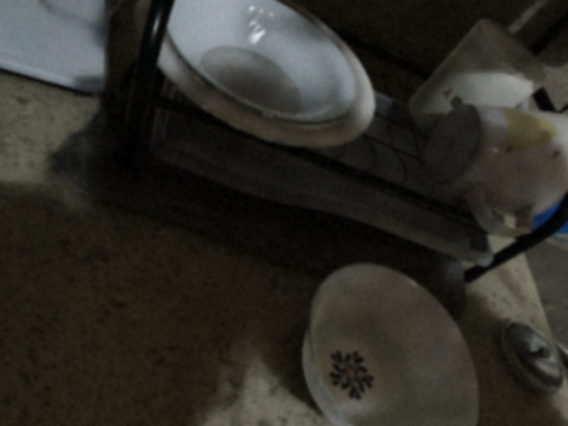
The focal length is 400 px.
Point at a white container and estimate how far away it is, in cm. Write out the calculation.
Position in the image: (539, 143)
Edge pixels: (455, 108), (559, 201)
Size in the image = sqrt((559 - 455)**2 + (201 - 108)**2) = 140 px
Actual size ~ 13.1 cm
Depth = focal length * actual size / size in the image = 400 * 13.1 / 140 = 37.4 cm
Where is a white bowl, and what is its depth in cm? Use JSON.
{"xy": [402, 357], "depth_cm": 35.4}
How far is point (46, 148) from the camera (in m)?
0.345
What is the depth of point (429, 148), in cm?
43.3
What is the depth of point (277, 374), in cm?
32.2
